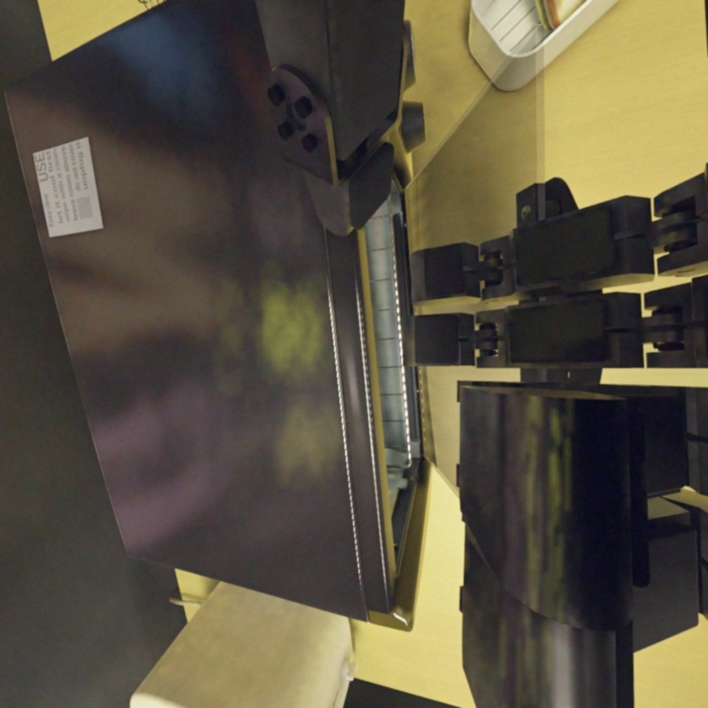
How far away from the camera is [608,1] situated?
0.232 metres

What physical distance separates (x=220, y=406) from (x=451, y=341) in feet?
0.448

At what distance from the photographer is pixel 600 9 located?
0.235 metres

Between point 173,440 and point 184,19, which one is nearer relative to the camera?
point 184,19

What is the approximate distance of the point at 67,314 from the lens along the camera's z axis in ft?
0.685

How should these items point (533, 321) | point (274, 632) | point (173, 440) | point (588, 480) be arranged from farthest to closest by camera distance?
point (274, 632) > point (173, 440) > point (533, 321) > point (588, 480)

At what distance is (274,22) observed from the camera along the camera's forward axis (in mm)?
63

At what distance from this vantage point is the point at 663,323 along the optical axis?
93 mm

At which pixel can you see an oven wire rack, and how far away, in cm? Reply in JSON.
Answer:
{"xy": [398, 318], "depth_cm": 26.8}

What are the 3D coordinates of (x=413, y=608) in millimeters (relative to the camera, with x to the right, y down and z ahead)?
(35, 147, 176)

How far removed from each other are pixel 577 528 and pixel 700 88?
400mm

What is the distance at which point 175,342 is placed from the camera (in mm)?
183

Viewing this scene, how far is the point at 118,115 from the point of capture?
0.550 ft

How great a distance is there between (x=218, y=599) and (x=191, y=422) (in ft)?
1.384

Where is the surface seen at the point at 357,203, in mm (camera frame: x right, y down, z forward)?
(1, -49, 99)

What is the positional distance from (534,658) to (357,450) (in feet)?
0.405

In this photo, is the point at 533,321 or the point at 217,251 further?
the point at 217,251

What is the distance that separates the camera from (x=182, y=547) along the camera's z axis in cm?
22.0
